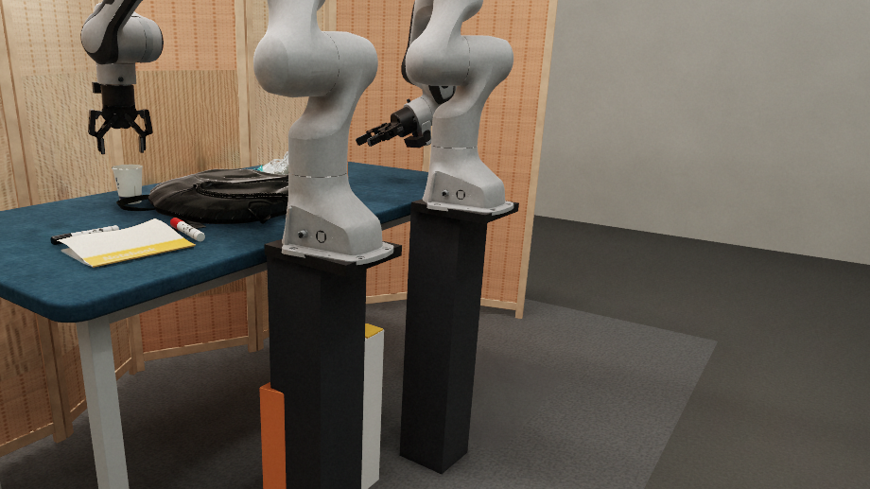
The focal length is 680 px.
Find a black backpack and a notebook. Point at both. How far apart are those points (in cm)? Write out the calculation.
Black backpack: pixel (259, 189), depth ≈ 160.6 cm
Notebook: pixel (107, 251), depth ≈ 127.4 cm
Gap in the image plane ≈ 30.1 cm
Depth gap = 160.6 - 127.4 = 33.2 cm
Straight-line distance = √(gap in the image plane² + depth gap²) = √(30.1² + 33.2²) = 44.8 cm
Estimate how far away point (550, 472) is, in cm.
186.5
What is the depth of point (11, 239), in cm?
138.7
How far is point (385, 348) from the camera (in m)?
2.62
